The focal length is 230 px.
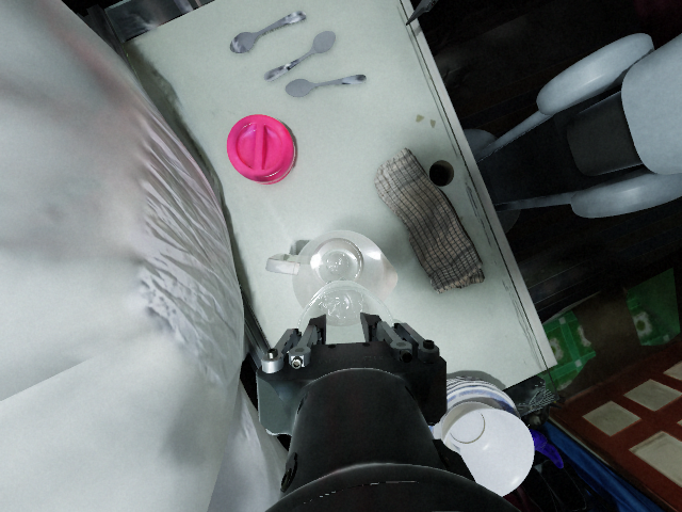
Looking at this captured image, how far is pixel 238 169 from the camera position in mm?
477

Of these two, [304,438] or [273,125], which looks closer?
[304,438]

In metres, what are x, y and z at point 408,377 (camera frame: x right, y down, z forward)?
(0.030, 0.053, 0.101)

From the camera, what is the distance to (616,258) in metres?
1.373

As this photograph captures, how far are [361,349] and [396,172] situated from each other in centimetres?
48.6

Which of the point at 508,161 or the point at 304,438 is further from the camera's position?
the point at 508,161

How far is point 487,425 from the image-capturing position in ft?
1.704

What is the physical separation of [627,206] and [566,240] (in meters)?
1.273

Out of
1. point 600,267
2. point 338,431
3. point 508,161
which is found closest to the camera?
point 338,431

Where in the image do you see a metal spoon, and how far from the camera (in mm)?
(242, 42), 502 mm

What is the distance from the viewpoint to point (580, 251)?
1.364 metres

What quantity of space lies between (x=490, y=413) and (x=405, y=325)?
55.9 centimetres

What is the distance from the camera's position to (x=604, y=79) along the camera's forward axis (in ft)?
1.216

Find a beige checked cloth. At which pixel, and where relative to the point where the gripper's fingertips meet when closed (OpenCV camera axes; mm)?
(429,208), offset (205, -169, 310)

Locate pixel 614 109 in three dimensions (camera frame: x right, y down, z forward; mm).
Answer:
(420, -225, 356)

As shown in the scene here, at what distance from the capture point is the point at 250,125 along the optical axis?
473 millimetres

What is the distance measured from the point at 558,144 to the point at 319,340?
0.589 metres

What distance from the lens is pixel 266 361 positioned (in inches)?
4.26

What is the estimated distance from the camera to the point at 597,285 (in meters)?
1.380
